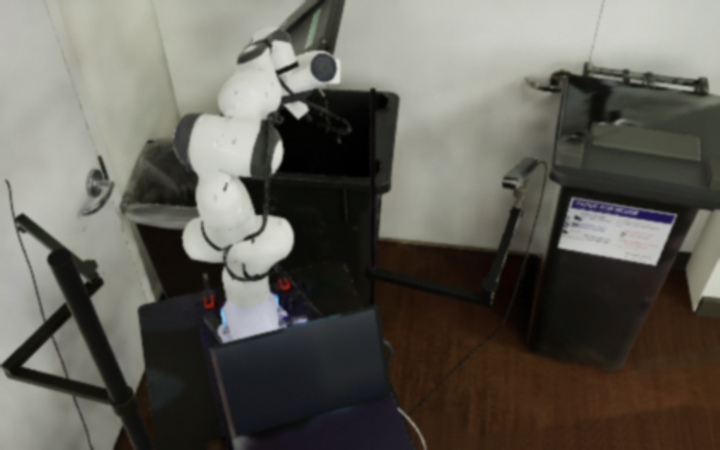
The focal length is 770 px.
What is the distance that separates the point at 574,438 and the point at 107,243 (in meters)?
1.73

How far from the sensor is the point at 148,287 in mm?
2884

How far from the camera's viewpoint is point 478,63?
267.2 centimetres

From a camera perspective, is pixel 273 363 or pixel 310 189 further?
pixel 310 189

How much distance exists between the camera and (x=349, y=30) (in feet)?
8.71

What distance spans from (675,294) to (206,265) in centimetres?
189.0

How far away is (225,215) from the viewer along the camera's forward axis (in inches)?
60.97

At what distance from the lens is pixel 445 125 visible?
113.73 inches

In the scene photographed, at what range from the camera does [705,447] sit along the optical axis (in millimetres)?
2688

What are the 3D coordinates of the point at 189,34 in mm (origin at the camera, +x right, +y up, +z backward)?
(-615, 686, -2780)

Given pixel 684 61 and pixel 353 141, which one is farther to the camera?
pixel 353 141

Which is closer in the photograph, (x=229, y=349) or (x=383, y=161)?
(x=229, y=349)

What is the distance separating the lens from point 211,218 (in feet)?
5.12

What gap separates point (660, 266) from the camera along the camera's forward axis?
243.3cm

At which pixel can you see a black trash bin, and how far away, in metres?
(612, 176), 2.157 metres

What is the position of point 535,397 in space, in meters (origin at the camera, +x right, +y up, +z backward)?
(0.643, -0.633, -2.835)

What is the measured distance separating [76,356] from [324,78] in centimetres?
120.6

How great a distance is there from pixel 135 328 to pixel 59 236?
0.71m
